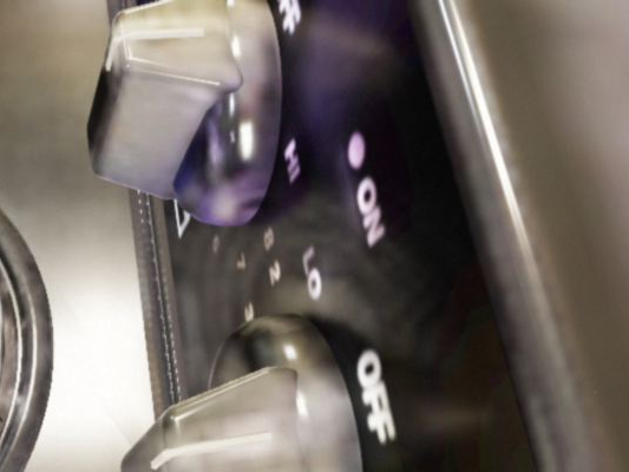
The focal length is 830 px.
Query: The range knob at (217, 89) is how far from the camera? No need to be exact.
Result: About 6 inches.
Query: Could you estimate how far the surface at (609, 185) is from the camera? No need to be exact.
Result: About 4 inches.
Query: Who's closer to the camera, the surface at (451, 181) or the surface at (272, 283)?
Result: The surface at (451, 181).
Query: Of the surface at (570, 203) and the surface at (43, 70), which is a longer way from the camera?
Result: The surface at (43, 70).
